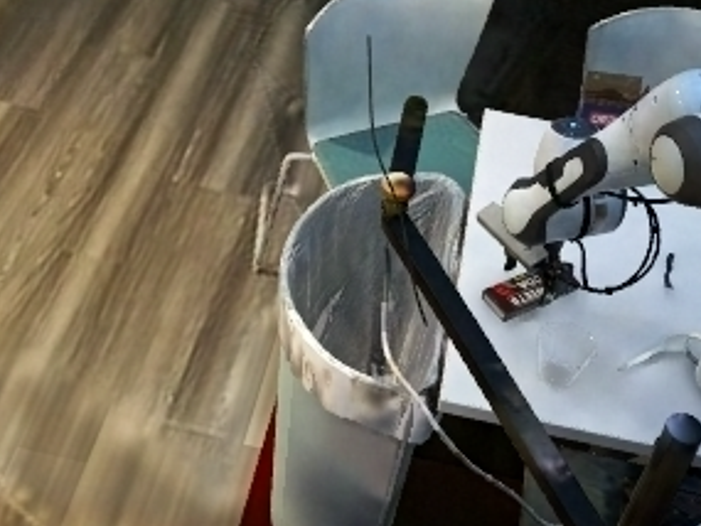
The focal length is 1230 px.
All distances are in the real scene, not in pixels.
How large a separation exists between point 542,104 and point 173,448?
165.3 cm

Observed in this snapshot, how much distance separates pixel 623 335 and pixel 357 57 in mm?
953

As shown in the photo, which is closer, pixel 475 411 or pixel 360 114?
pixel 475 411

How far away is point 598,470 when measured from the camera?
1775mm

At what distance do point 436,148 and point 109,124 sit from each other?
1.059m

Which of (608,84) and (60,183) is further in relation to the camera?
(60,183)

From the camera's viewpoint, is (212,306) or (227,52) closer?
(212,306)

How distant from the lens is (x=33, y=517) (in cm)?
248.2

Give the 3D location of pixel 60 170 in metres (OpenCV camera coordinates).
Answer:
(-0.764, -0.243, 3.217)

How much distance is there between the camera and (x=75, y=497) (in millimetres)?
2526

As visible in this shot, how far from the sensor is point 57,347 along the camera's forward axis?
279.7 centimetres

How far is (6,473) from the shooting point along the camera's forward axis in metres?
2.547

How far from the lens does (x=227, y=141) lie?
338.1 cm

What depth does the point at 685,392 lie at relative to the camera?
1972mm

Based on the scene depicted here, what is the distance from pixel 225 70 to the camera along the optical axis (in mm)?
3610

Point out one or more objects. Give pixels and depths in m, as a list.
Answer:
- clear plastic container (559, 347): 1.970 m

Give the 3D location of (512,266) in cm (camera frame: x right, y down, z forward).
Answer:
(27.4, 0.6, 207.8)

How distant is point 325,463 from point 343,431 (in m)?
0.118
